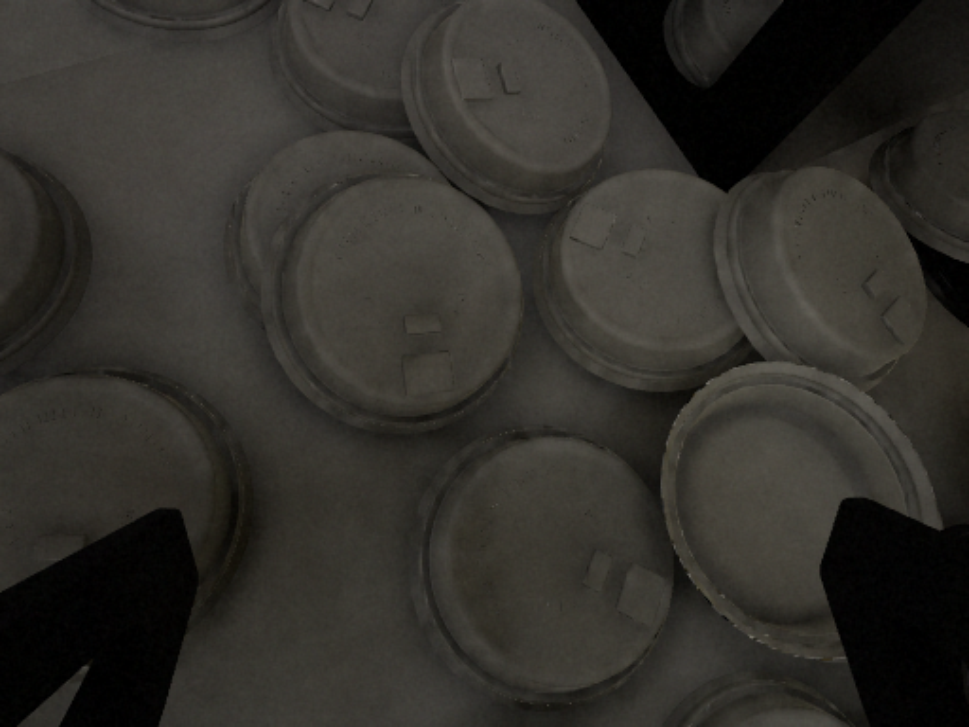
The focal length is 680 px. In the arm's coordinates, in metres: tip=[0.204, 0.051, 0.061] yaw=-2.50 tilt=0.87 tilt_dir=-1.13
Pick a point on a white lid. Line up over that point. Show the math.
White lid: at (525, 589)
Going straight down, the gripper lands at: (407, 575)
Offset right in the image: about 0.031 m
Offset up in the image: about -0.004 m
Image right, in the arm's axes = (cos(yaw), sin(yaw)) = (cos(-2.50), sin(-2.50)) = (-0.801, -0.598)
Image up, in the arm's axes = (-sin(yaw), cos(yaw)) = (0.598, -0.801)
Move = offset right * image right + offset up * image up = 0.031 * (-0.801, -0.598) + (-0.004) * (0.598, -0.801) = (-0.027, -0.015) m
New position = tip + move = (0.204, 0.051) + (-0.027, -0.015) = (0.177, 0.036) m
Distance to move = sqrt((-0.027)^2 + (-0.015)^2) = 0.031 m
Lined up already (within 0.02 m)? 0.031 >= 0.02, so no
